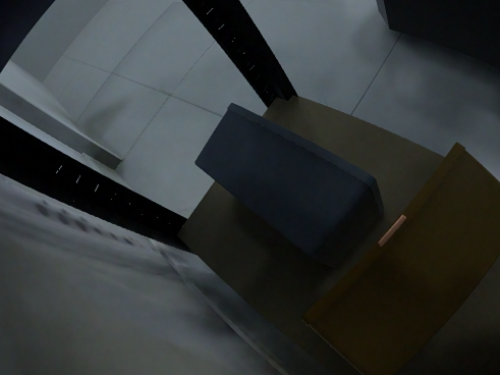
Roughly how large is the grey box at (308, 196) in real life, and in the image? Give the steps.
Physical size ≈ 22.2 cm
Endpoints: (209, 136), (366, 231)
Apparent size = √((366 − 209)² + (231 − 136)²) = 184 px
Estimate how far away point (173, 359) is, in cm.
24.3
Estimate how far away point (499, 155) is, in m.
0.410
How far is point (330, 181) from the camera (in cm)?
27.8
